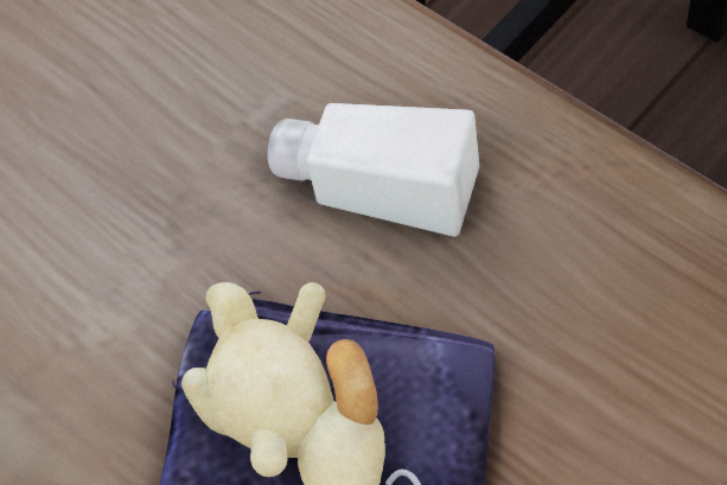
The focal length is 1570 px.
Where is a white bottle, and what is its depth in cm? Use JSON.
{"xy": [386, 182], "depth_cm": 55.7}
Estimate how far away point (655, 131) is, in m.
1.417
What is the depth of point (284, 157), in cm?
57.6
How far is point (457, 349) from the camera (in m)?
0.539
